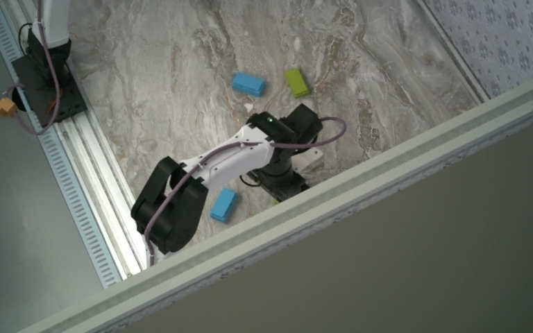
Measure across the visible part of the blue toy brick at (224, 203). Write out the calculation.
Actual span ≈ 6.5 cm
Endpoints: (216, 219), (231, 190)
Span in the image = √((231 - 216)² + (219 - 190)²) = 33 px
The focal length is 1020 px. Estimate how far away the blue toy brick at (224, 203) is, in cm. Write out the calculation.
Distance = focal length · actual span / span in the image = 1020 · 6.5 / 33 = 200.9 cm
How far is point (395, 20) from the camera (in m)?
2.18
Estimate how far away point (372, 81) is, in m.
2.12
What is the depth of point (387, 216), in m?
0.98
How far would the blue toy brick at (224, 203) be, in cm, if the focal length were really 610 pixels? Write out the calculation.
Distance = focal length · actual span / span in the image = 610 · 6.5 / 33 = 120.2 cm
